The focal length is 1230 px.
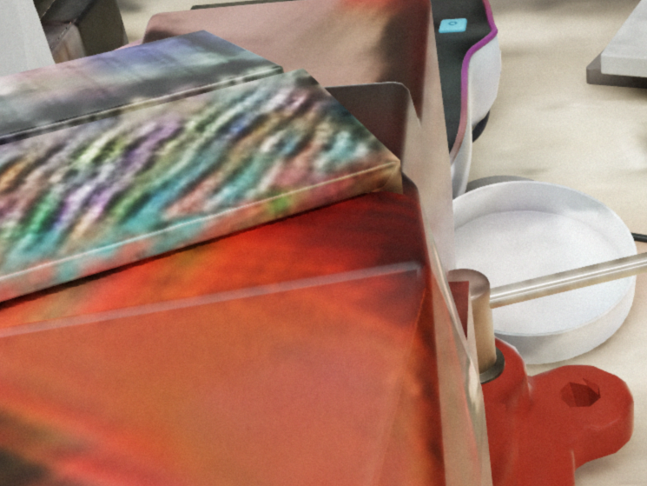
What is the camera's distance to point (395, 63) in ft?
1.076

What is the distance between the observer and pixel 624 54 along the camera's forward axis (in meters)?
0.553

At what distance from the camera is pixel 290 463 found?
21.2 cm

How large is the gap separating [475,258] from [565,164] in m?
0.100

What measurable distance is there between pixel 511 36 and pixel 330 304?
0.471 meters

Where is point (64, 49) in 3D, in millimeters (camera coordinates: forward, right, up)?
(623, -131, 98)

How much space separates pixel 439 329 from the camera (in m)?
0.221

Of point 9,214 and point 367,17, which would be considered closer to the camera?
point 9,214

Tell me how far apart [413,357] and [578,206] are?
259mm

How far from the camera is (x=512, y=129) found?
1.867 feet

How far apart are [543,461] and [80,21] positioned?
0.387 metres

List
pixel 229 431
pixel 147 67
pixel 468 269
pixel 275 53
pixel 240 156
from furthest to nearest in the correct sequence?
pixel 468 269
pixel 275 53
pixel 147 67
pixel 240 156
pixel 229 431

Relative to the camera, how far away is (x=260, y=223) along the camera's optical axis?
0.742 feet

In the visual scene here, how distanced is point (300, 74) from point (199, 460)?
84 mm

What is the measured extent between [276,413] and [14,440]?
0.149 feet

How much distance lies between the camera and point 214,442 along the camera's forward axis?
8.37 inches

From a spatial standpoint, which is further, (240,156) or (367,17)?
(367,17)

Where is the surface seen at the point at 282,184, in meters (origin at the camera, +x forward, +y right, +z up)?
(0.227, -0.008, 0.011)

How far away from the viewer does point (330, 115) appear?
0.794 feet

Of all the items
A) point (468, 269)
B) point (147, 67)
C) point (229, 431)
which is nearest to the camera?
point (229, 431)

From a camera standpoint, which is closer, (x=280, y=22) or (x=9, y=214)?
(x=9, y=214)

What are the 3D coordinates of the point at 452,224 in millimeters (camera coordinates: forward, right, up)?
(390, 41, 6)

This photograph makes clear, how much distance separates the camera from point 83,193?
23.0 centimetres
